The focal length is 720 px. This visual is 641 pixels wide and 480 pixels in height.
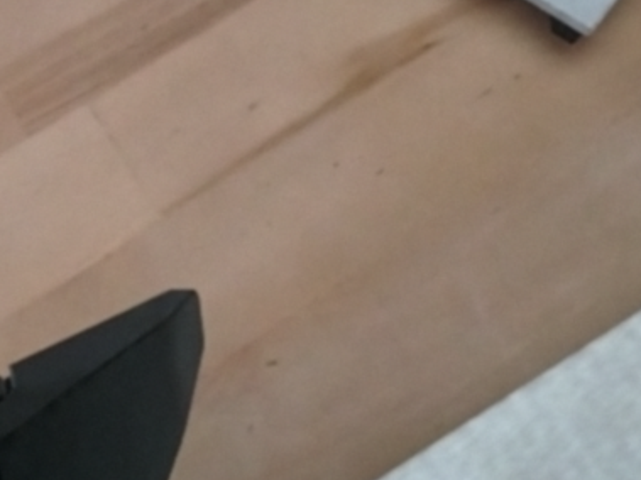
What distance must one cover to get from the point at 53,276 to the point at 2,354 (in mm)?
26

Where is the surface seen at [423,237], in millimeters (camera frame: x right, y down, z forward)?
(31, 0, 212)

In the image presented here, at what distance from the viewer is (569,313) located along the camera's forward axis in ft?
0.66

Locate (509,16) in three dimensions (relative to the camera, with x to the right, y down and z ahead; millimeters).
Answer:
(60, -70, 230)

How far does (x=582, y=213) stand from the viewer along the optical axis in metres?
0.21

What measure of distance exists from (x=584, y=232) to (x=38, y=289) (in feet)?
0.53

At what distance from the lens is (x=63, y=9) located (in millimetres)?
247

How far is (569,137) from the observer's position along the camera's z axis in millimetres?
216

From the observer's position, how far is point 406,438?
0.642ft

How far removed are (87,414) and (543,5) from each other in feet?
0.61

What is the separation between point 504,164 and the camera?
21.6cm

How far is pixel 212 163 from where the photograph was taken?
0.740 ft

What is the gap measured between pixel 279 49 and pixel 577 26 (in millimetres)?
90

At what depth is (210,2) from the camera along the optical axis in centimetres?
24.2

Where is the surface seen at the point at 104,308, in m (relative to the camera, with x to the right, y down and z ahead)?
(-0.063, 0.020, 0.215)

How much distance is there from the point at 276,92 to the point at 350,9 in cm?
3.7

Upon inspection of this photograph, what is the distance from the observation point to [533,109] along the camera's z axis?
220mm
